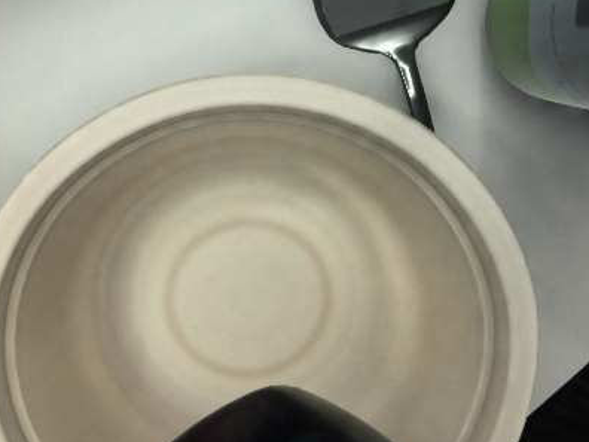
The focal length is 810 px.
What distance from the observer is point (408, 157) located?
21.0 centimetres

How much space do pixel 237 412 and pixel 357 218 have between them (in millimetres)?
141

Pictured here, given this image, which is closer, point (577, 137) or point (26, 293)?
point (26, 293)

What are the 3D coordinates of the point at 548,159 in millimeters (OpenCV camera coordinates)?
(84, -20, 272)

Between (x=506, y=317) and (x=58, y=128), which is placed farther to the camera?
(x=58, y=128)

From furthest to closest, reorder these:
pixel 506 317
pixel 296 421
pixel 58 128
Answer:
1. pixel 58 128
2. pixel 506 317
3. pixel 296 421

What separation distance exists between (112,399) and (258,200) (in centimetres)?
8.1

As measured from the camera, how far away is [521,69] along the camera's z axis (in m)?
0.236

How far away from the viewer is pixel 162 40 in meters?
0.253

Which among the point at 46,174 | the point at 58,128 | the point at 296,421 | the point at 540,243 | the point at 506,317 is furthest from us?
the point at 540,243

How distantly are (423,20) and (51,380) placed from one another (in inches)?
6.25

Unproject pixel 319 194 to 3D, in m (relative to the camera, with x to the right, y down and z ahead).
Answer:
(0.008, -0.009, 0.265)

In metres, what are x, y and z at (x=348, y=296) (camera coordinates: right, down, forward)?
(0.018, 0.026, 0.275)

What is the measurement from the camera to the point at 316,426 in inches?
4.98

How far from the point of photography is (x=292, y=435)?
0.125 m

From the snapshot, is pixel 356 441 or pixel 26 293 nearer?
pixel 356 441

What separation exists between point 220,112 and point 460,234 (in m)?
0.073

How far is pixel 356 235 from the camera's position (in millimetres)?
269

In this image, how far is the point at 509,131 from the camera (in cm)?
26.8

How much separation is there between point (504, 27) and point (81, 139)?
124mm

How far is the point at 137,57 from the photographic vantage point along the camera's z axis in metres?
0.254

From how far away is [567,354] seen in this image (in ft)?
0.944

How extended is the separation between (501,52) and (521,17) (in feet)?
0.076
